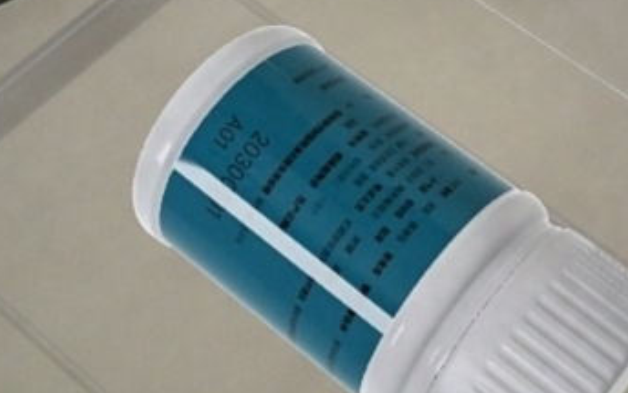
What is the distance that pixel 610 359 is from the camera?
14.2 centimetres

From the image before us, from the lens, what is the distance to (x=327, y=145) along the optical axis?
15.7 centimetres

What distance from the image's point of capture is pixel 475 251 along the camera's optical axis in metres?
0.15

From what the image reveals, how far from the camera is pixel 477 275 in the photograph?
0.488 ft

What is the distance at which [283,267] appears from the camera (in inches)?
6.19

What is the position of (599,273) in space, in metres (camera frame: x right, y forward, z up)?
(0.037, 0.150, -0.010)

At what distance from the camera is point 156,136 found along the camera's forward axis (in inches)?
6.45

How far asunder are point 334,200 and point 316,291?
0.01 m

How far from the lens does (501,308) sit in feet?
0.48

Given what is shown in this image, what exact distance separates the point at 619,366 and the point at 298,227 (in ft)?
0.15

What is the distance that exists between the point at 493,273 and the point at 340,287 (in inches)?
0.78

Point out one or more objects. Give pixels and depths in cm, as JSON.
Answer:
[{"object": "white bottle", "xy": [305, 214], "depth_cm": 15.5}]

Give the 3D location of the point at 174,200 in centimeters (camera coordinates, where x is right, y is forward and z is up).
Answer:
(-1.9, 16.5, 0.0)

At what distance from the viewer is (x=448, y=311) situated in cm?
14.8
